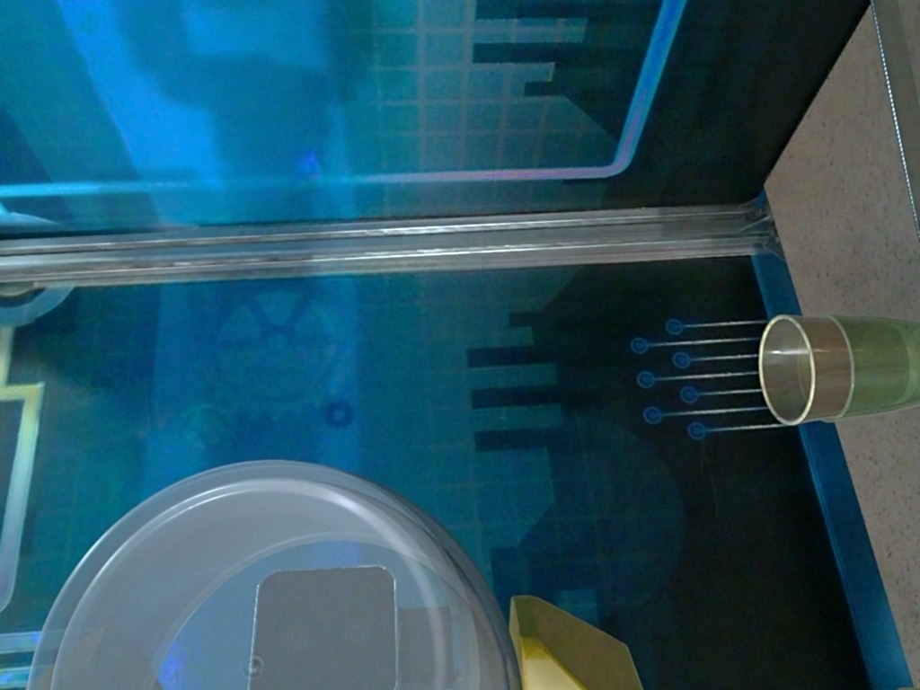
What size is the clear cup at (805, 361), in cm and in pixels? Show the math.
Physical size ≈ 6.9 cm
Edges: (805, 316), (805, 422)
Apparent size = 422 - 316 = 106 px
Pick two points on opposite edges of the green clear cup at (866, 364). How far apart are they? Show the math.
Physical size ≈ 6.6 cm
Edges: (866, 315), (866, 416)
Apparent size = 416 - 315 = 101 px
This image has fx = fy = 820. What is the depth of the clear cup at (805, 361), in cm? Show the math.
Distance from the camera = focal length * physical size / apparent size = 820 * 6.9 / 106 = 53.4 cm
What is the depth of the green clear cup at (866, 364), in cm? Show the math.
Distance from the camera = focal length * physical size / apparent size = 820 * 6.6 / 101 = 53.6 cm
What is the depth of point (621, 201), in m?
0.825
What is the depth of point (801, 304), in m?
0.737
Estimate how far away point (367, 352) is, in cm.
79.2
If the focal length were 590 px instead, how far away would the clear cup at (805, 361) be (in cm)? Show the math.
Distance from the camera = focal length * physical size / apparent size = 590 * 6.9 / 106 = 38.4 cm
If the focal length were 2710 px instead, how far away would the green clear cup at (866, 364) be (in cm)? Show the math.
Distance from the camera = focal length * physical size / apparent size = 2710 * 6.6 / 101 = 177.1 cm
